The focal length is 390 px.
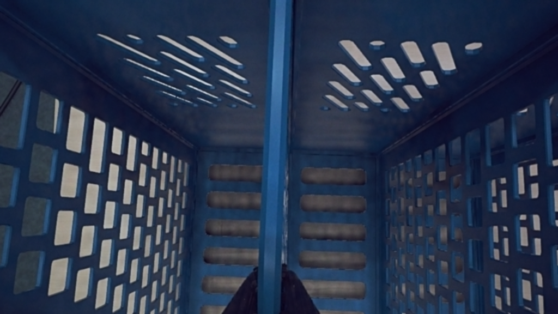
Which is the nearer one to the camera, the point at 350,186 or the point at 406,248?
the point at 406,248

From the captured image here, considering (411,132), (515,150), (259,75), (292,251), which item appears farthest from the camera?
(292,251)

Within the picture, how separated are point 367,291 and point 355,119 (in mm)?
168

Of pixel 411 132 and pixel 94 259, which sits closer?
pixel 94 259

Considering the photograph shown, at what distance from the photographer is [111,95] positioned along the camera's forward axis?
0.587 ft

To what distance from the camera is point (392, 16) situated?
10.9 centimetres

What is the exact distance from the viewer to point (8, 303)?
0.117 m

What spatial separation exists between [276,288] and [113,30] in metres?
0.101

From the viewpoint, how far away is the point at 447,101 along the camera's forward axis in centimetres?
18.7

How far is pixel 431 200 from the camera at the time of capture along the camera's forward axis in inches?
8.40

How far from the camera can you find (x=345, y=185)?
1.107ft

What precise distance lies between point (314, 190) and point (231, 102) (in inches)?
6.24

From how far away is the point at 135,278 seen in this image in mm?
341

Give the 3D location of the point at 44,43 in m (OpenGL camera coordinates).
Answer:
(-0.078, 0.037, -0.128)

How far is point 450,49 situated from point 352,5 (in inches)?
1.78

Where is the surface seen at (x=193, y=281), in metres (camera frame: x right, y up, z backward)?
(-0.072, -0.105, -0.328)

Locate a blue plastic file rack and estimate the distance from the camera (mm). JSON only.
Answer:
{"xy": [88, 65], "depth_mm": 151}

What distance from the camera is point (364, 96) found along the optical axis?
0.184 metres
